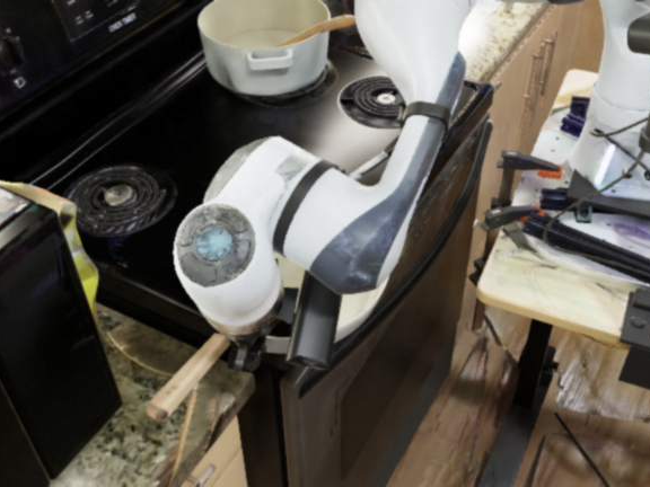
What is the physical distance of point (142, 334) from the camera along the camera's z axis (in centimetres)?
114.6

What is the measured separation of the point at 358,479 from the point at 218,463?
0.45 metres

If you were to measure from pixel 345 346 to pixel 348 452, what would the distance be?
0.36m

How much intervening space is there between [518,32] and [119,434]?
50.04 inches

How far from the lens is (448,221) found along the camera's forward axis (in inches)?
52.30

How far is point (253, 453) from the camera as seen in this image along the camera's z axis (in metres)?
1.26

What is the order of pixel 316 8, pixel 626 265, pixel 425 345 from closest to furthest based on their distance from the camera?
1. pixel 626 265
2. pixel 316 8
3. pixel 425 345

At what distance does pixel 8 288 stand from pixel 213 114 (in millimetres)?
728

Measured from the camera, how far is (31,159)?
132.8 centimetres

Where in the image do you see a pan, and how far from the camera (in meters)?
[219,343], 0.983 meters

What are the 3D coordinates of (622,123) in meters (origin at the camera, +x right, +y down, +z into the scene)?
(0.446, -0.180, 1.185)

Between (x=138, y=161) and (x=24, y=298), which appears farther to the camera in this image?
(x=138, y=161)

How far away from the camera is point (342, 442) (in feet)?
4.46

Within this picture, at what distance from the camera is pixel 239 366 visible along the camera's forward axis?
898 mm

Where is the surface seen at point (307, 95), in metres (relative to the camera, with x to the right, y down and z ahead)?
(-0.034, -0.289, 1.554)

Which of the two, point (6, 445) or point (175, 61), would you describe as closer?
point (6, 445)

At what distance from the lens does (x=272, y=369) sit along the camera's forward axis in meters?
1.08

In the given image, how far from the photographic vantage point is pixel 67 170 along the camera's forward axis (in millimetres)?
1324
